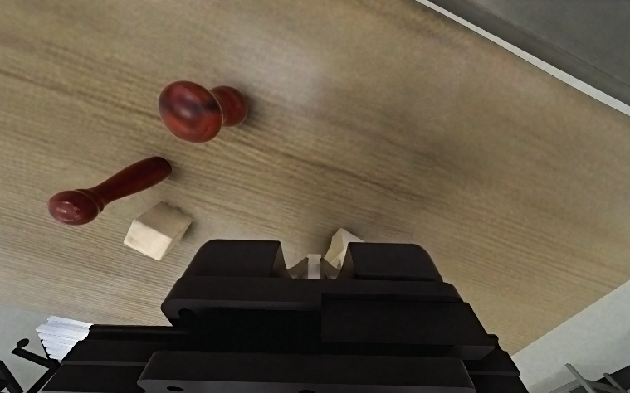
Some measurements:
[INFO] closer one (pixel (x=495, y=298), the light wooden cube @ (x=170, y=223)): the light wooden cube @ (x=170, y=223)
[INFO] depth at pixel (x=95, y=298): 9.5 inches
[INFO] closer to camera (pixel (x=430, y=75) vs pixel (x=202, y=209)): pixel (x=430, y=75)
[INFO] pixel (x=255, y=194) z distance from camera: 6.8 inches
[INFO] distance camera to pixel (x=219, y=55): 5.0 inches
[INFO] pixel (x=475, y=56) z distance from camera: 4.9 inches
